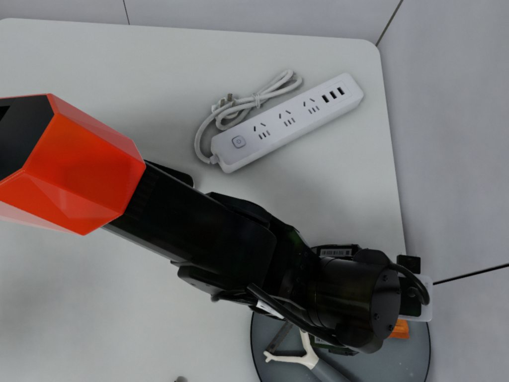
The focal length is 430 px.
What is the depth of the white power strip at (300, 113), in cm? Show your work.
Real span: about 24.6 cm
Edges: (210, 160), (357, 84)
Span in the image = sqrt((357 - 210)^2 + (160 - 84)^2) = 165 px
Distance = focal length * real span / span in the image = 430 * 24.6 / 165 = 64.1 cm
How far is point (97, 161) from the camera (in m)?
0.270
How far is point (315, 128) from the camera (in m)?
0.644
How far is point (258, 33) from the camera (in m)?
0.689
